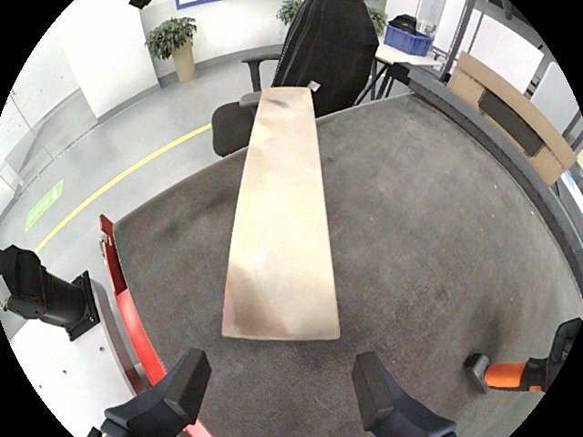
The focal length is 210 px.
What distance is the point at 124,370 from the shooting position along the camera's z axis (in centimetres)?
20.2

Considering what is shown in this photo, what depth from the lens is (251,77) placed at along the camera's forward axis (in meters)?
1.09

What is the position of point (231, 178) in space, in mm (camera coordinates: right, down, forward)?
(-95, -63, 327)

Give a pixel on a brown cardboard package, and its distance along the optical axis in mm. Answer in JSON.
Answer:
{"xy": [260, 290], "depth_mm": 98}

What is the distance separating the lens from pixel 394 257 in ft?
0.88

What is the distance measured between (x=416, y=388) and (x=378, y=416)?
21.2 centimetres

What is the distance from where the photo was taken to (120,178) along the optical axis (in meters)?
1.36

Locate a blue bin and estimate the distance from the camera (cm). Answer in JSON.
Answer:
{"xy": [404, 35], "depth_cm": 102.3}

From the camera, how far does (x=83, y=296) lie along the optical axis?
233mm

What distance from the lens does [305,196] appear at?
0.411 ft

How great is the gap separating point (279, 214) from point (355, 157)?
0.29m

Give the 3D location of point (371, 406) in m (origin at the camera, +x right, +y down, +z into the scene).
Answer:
(0.036, 0.086, 0.065)

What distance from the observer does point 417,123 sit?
45.4 centimetres

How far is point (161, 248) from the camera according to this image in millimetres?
262

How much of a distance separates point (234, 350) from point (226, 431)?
110mm

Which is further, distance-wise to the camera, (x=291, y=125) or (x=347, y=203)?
(x=347, y=203)

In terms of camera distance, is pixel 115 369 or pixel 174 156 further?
pixel 174 156

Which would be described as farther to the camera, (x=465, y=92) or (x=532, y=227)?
(x=465, y=92)

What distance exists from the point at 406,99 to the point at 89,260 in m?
1.95
